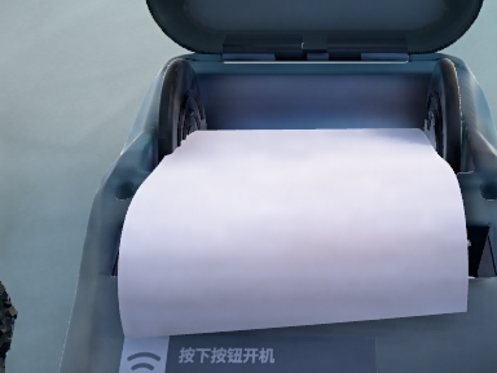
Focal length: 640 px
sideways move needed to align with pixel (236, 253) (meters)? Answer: Roughly 0.011 meters to the left for pixel (236, 253).
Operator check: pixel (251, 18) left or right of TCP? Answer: Easy: left.
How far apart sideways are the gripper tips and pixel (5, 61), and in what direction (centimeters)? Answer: 11.3 centimeters to the left, approximately.
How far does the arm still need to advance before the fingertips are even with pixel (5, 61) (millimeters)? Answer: That'd be 146 millimeters.
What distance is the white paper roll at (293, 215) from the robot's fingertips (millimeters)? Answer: The gap is 14 millimeters.
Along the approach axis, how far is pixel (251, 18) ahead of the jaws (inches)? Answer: Looks like 3.9 inches.
